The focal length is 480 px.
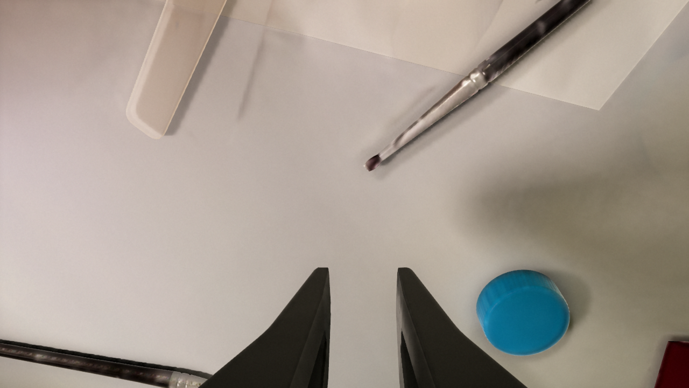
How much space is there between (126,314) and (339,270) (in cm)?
8.4

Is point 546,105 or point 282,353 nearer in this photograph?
point 282,353

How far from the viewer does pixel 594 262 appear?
17.2 cm

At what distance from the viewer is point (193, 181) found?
162mm

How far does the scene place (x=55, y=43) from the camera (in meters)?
0.145

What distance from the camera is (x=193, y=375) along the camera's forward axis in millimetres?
193

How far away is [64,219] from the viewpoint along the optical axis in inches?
6.62

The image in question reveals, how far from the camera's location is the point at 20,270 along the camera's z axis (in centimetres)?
17.7

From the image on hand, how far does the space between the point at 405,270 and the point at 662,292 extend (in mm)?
122

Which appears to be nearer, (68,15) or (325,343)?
(325,343)

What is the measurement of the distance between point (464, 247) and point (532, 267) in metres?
0.026

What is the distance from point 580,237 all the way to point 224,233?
124 mm

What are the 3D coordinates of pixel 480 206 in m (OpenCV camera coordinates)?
(0.046, 0.004, 0.164)

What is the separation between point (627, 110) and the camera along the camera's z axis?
150 millimetres

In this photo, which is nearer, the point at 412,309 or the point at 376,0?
the point at 412,309

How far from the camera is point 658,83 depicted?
0.482ft

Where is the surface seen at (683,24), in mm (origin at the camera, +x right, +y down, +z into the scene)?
(98, -49, 140)
